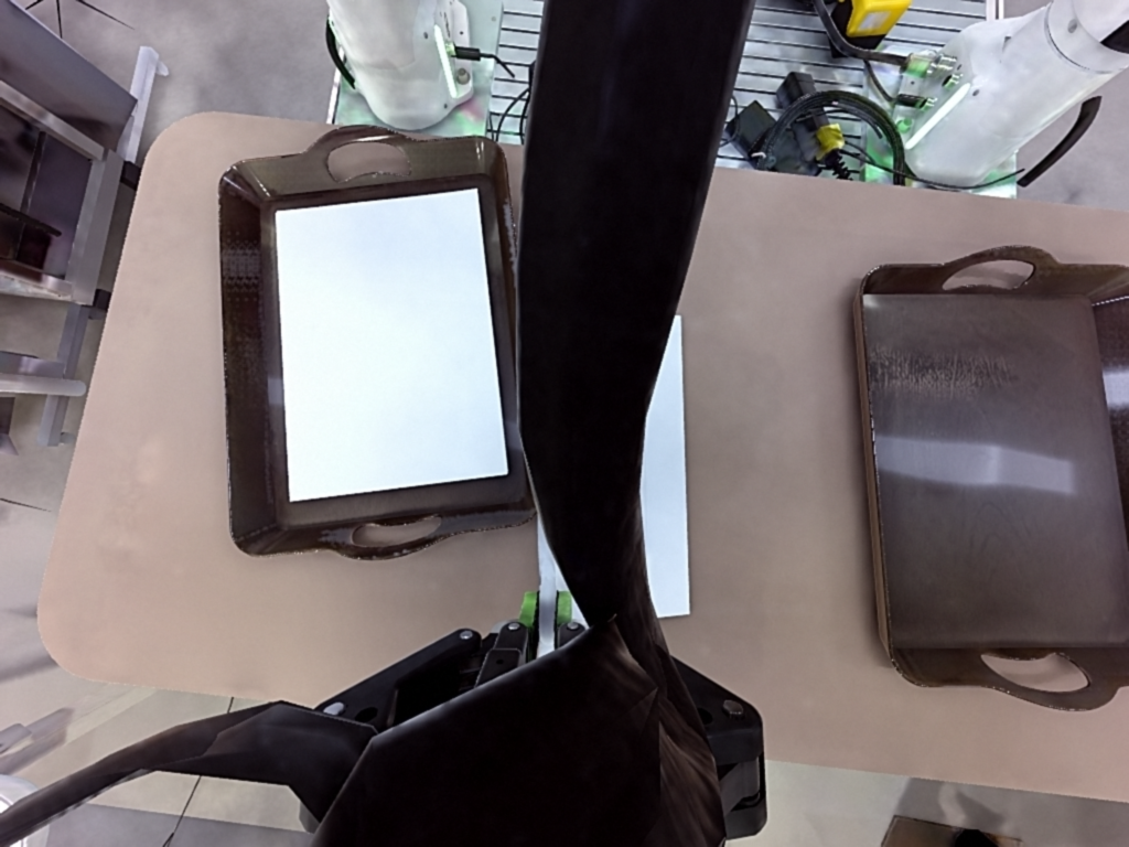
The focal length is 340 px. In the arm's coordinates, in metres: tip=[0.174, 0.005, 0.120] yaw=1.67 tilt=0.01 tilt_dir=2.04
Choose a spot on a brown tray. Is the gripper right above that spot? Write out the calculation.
Brown tray: pixel (248, 430)
Where the gripper would land: (554, 540)
Error right in the picture ≈ -0.294 m
Error up in the picture ≈ 0.107 m
Picture right, in the arm's axes = (cos(yaw), sin(yaw)) = (cos(1.67), sin(1.67)) = (-0.099, 0.995)
Picture up, in the arm's axes = (-sin(yaw), cos(yaw)) = (-0.995, -0.099)
Move = error right × picture right + error up × picture up = -0.294 × (-0.099, 0.995) + 0.107 × (-0.995, -0.099) = (-0.077, -0.303) m
Goal = tip + move = (0.174, 0.005) + (-0.077, -0.303) = (0.097, -0.298) m
Length of the move = √((-0.077)² + (-0.303)²) = 0.313 m
Lined up (within 0.02 m)? 0.313 ≥ 0.02, so no
